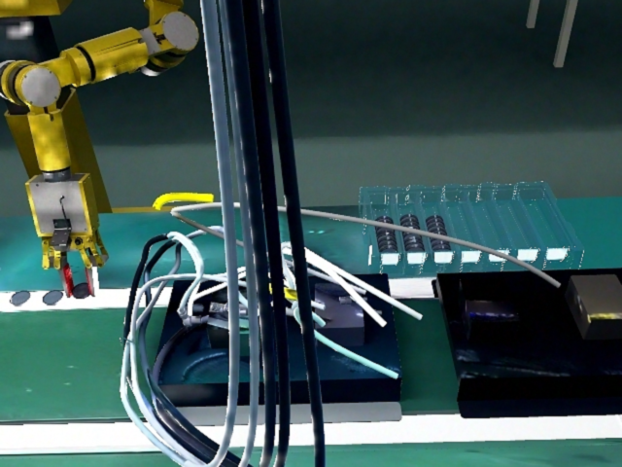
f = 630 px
Find the distance between the point at (x=245, y=88) and the point at (x=376, y=350). [centimetres] Tell me briefly.
Answer:
My estimate is 63.1 cm.
Where along the depth axis is the point at (x=137, y=346), counting from the camera, in centimetres? Tell me briefly.
Answer:
Roughly 102.9 cm.
Could you tell me how far apart the point at (x=504, y=464) and the point at (x=541, y=281) really are, in centimetres? Tell me briefly.
Answer:
Best guess: 31.9 cm.
